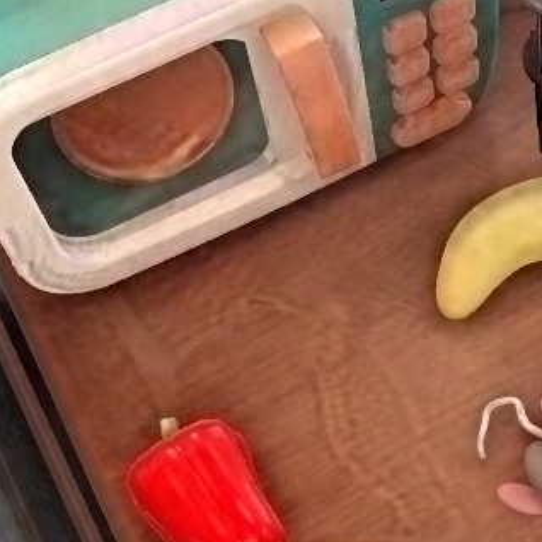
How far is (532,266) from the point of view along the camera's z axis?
60.1cm

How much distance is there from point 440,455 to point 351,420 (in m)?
0.04

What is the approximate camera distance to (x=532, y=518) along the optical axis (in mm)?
555

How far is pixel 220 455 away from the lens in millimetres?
541

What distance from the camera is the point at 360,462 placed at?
57.5cm

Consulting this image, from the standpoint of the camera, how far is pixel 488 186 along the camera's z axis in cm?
62.2

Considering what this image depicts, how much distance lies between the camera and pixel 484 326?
59.3 cm

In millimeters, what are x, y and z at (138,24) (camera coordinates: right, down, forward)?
(-46, -85, 499)

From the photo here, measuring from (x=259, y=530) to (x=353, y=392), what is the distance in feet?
0.27

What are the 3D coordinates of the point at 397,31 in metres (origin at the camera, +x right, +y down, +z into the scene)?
(0.048, -0.091, 0.546)

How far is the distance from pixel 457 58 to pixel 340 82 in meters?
0.05

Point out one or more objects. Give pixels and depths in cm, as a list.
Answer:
- yellow banana (490, 251): 57.9 cm
- red bell pepper (219, 501): 53.6 cm

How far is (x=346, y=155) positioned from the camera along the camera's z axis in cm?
58.6

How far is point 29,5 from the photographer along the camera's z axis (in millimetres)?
509
